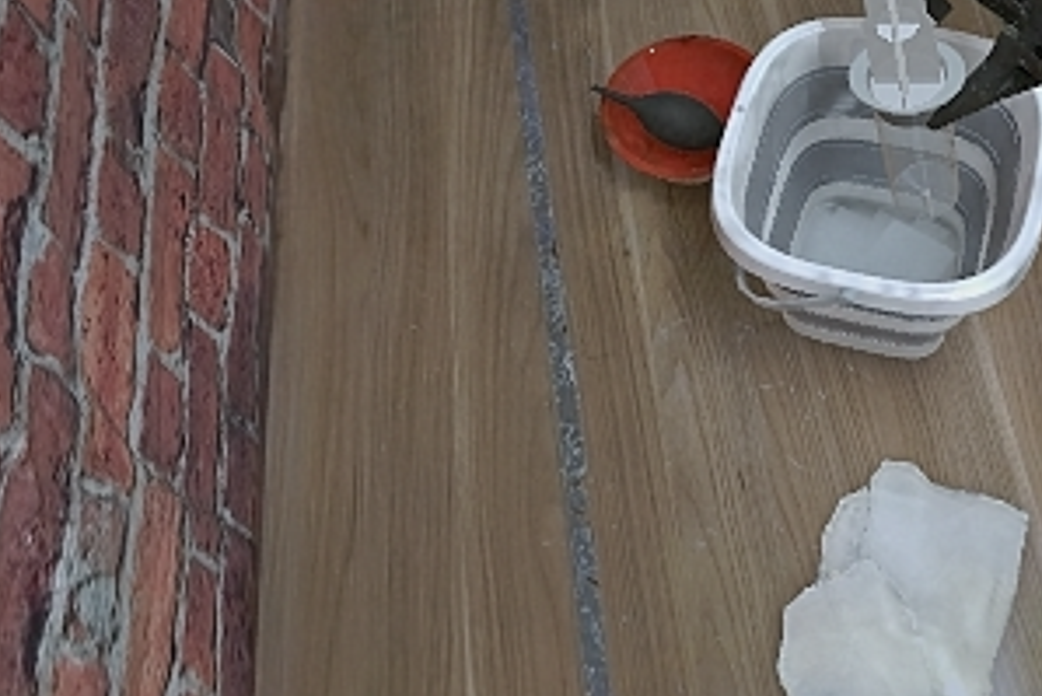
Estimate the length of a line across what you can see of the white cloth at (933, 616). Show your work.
Physical size ≈ 14.3 cm
Opposite edges: (811, 586), (1003, 634)
Size in pixels = √((1003 − 811)² + (634 − 586)²) = 198 px
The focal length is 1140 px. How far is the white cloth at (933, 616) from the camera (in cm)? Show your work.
Depth = focal length × physical size ÷ size in pixels = 1140 × 14.3 ÷ 198 = 82.3 cm
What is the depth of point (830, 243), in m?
1.02
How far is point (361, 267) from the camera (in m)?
1.07
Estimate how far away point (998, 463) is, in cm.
90.8
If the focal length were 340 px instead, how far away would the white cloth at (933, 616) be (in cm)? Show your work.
Depth = focal length × physical size ÷ size in pixels = 340 × 14.3 ÷ 198 = 24.6 cm
